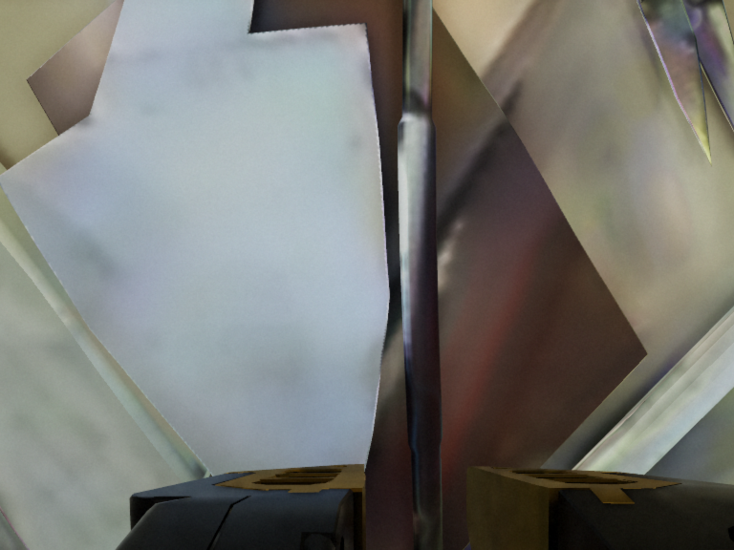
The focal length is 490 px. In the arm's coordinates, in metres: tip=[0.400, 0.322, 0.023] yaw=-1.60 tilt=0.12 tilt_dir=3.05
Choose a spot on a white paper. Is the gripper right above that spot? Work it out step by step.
White paper: pixel (212, 159)
Where the gripper would land: (408, 442)
Gap right in the picture ≈ -0.051 m
Gap up in the picture ≈ 0.081 m
Picture right, in the arm's axes = (cos(yaw), sin(yaw)) = (cos(-1.60), sin(-1.60)) = (-0.029, -1.000)
Picture up, in the arm's axes = (-sin(yaw), cos(yaw)) = (1.000, -0.029)
Move = gap right · picture right + gap up · picture up = -0.051 · (-0.029, -1.000) + 0.081 · (1.000, -0.029) = (0.082, 0.049) m
New position = tip + move = (0.400, 0.322) + (0.082, 0.049) = (0.482, 0.371) m
Distance to move = √(0.082² + 0.049²) = 0.096 m
Lined up (within 0.02 m)? 0.096 ≥ 0.02, so no
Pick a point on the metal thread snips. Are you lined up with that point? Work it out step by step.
Metal thread snips: pixel (695, 41)
Where the gripper would land: (408, 442)
Gap right in the picture ≈ 0.075 m
Gap up in the picture ≈ 0.111 m
Picture right, in the arm's axes = (cos(yaw), sin(yaw)) = (cos(-1.60), sin(-1.60)) = (-0.029, -1.000)
Picture up, in the arm's axes = (-sin(yaw), cos(yaw)) = (1.000, -0.029)
Move = gap right · picture right + gap up · picture up = 0.075 · (-0.029, -1.000) + 0.111 · (1.000, -0.029) = (0.109, -0.078) m
New position = tip + move = (0.400, 0.322) + (0.109, -0.078) = (0.509, 0.244) m
Distance to move = √(0.109² + (-0.078)²) = 0.134 m
Lined up (within 0.02 m)? 0.134 ≥ 0.02, so no
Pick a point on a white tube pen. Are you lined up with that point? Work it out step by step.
White tube pen: pixel (721, 349)
Where the gripper would land: (408, 442)
Gap right in the picture ≈ 0.088 m
Gap up in the picture ≈ 0.029 m
Picture right, in the arm's axes = (cos(yaw), sin(yaw)) = (cos(-1.60), sin(-1.60)) = (-0.029, -1.000)
Picture up, in the arm's axes = (-sin(yaw), cos(yaw)) = (1.000, -0.029)
Move = gap right · picture right + gap up · picture up = 0.088 · (-0.029, -1.000) + 0.029 · (1.000, -0.029) = (0.026, -0.089) m
New position = tip + move = (0.400, 0.322) + (0.026, -0.089) = (0.426, 0.233) m
Distance to move = √(0.026² + (-0.089)²) = 0.093 m
Lined up (within 0.02 m)? 0.093 ≥ 0.02, so no
